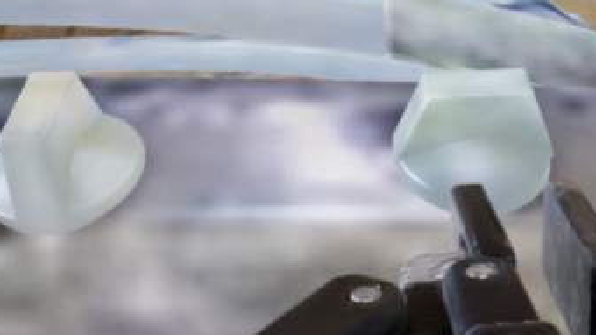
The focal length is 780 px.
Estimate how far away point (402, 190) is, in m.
0.233
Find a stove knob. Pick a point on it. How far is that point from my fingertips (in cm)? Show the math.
Where the fingertips would meet: pixel (513, 223), depth ≈ 16.7 cm
Stove knob: pixel (488, 120), depth ≈ 22.6 cm
Forward = object depth - fingertip depth = 22.6 - 16.7 = 5.9 cm
Right of the fingertips ≈ 0.3 cm
Down from the fingertips ≈ -2.5 cm
Straight-line distance = sqrt(forward^2 + right^2 + down^2) = sqrt(5.9^2 + 0.3^2 + (-2.5)^2) = 6.4 cm
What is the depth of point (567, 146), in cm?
24.9
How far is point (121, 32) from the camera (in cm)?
113.8
